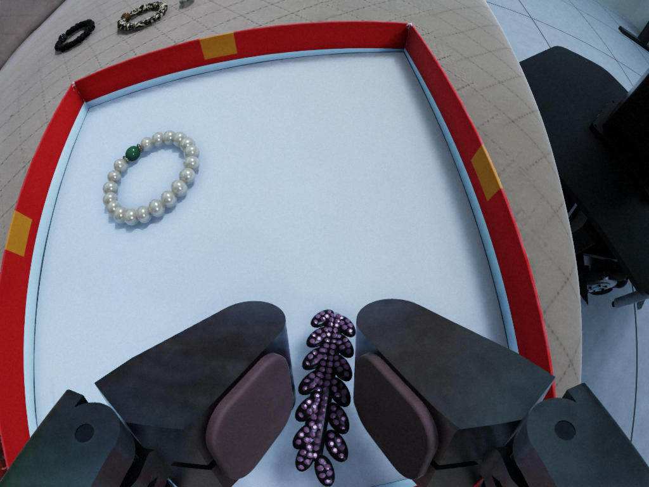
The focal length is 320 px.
Q1. distance the black cream hair tie located at (122, 26) and the dark purple rhinestone barrette located at (311, 448)
A1. 0.396 m

Q2. Which is closer: the white pearl bracelet located at (187, 147), the dark purple rhinestone barrette located at (311, 448)?
A2. the dark purple rhinestone barrette

Q3. Find out if the black cream hair tie located at (122, 26) is farther than 0.5 m from the camera
A3. no

Q4. How much farther from the viewer is point (421, 23) than point (482, 311)?
A4. 0.097 m

Q5. Estimate how far from the lens point (162, 115) is.
A5. 0.183 m

